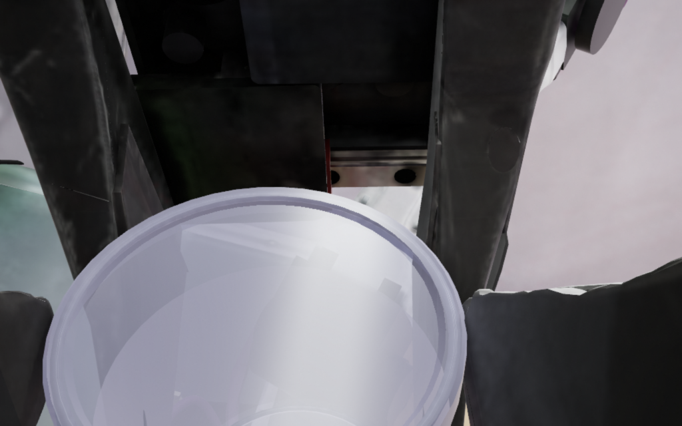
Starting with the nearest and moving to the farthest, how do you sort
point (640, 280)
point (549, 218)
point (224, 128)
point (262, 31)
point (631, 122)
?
point (640, 280), point (262, 31), point (224, 128), point (631, 122), point (549, 218)

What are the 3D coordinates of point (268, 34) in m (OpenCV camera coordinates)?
(-0.015, -0.037, 0.166)

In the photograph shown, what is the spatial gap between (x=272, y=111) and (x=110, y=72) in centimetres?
4.0

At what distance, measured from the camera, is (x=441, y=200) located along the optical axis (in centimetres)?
15.3

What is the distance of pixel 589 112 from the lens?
2.271ft

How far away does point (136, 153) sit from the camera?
166 millimetres

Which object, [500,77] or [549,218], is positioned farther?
[549,218]

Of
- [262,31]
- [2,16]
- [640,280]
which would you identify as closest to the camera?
[640,280]

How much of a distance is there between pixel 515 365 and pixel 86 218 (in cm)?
9.4

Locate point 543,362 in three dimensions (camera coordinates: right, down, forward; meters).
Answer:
(0.020, 0.015, 0.081)

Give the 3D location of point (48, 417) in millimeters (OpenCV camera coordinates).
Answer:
(-187, 130, 520)

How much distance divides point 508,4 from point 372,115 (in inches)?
2.99

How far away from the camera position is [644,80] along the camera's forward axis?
2.213 ft

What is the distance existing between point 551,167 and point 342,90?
0.55 meters

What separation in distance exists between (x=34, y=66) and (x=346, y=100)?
0.273 feet

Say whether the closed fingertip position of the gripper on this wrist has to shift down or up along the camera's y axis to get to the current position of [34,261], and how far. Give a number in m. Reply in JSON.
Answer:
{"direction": "down", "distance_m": 0.029}

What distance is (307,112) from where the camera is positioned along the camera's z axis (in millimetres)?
184

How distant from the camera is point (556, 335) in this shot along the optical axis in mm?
77

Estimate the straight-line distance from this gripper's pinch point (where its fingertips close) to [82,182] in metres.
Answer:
0.05

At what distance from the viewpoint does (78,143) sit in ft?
0.50

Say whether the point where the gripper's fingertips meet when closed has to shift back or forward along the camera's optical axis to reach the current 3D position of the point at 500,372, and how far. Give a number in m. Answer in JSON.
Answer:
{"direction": "back", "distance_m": 0.025}

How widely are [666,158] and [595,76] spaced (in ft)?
0.32

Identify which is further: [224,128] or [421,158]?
[421,158]

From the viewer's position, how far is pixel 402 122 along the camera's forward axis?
0.703 feet

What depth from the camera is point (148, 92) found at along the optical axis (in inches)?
7.05

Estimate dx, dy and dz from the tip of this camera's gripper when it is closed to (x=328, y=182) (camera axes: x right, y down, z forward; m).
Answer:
(0.009, -0.018, 0.083)
